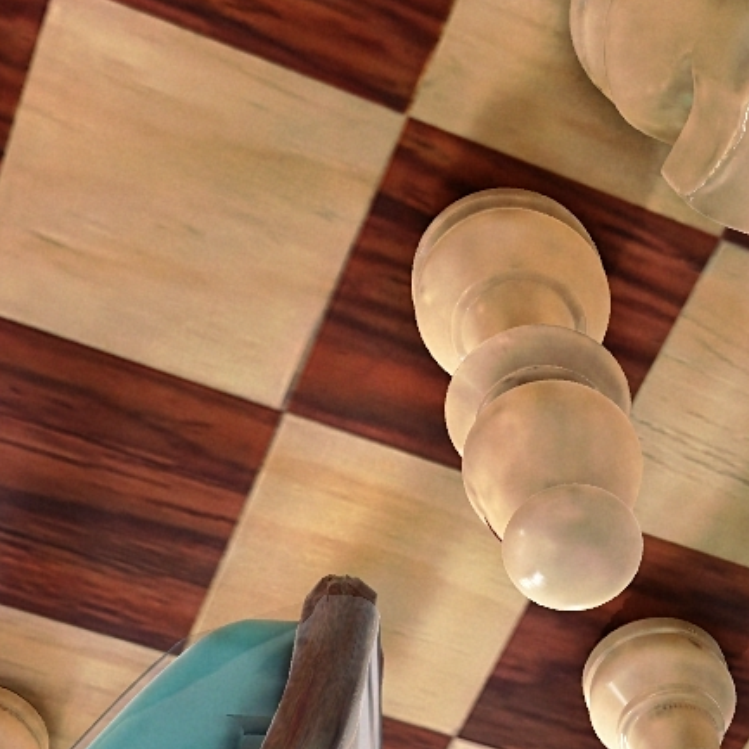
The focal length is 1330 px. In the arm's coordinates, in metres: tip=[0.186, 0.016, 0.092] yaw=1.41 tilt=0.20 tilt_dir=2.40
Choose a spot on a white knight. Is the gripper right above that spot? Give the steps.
White knight: at (736, 96)
Spot straight below the gripper: (626, 490)
Error right in the picture ≈ 0.006 m
Error up in the picture ≈ 0.024 m
Picture right, in the arm's axes = (cos(yaw), sin(yaw)) = (cos(1.41), sin(1.41)) = (0.160, 0.987)
Picture up, in the arm's axes = (-sin(yaw), cos(yaw)) = (-0.987, 0.160)
Move = error right × picture right + error up × picture up = 0.006 × (0.160, 0.987) + 0.024 × (-0.987, 0.160) = (-0.023, 0.010) m
New position = tip + move = (0.186, 0.016) + (-0.023, 0.010) = (0.163, 0.026) m
Distance to move = √((-0.023)² + 0.010²) = 0.025 m
Lined up (within 0.02 m)? 0.025 ≥ 0.02, so no
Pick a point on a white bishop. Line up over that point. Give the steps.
White bishop: at (545, 454)
Spot straight below the gripper: (626, 490)
Error right in the picture ≈ -0.006 m
Error up in the picture ≈ 0.003 m
Picture right, in the arm's axes = (cos(yaw), sin(yaw)) = (cos(1.41), sin(1.41)) = (0.160, 0.987)
Picture up, in the arm's axes = (-sin(yaw), cos(yaw)) = (-0.987, 0.160)
Move = error right × picture right + error up × picture up = -0.006 × (0.160, 0.987) + 0.003 × (-0.987, 0.160) = (-0.004, -0.005) m
New position = tip + move = (0.186, 0.016) + (-0.004, -0.005) = (0.182, 0.011) m
Distance to move = √((-0.004)² + (-0.005)²) = 0.006 m
Lined up already (within 0.02 m)? 0.006 < 0.02, so yes
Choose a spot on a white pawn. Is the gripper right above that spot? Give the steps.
White pawn: at (677, 685)
Spot straight below the gripper: (626, 490)
Error right in the picture ≈ 0.014 m
Error up in the picture ≈ -0.040 m
Picture right, in the arm's axes = (cos(yaw), sin(yaw)) = (cos(1.41), sin(1.41)) = (0.160, 0.987)
Picture up, in the arm's axes = (-sin(yaw), cos(yaw)) = (-0.987, 0.160)
Move = error right × picture right + error up × picture up = 0.014 × (0.160, 0.987) + (-0.040) × (-0.987, 0.160) = (0.042, 0.007) m
New position = tip + move = (0.186, 0.016) + (0.042, 0.007) = (0.228, 0.023) m
Distance to move = √(0.042² + 0.007²) = 0.043 m
Lined up (within 0.02 m)? 0.043 ≥ 0.02, so no
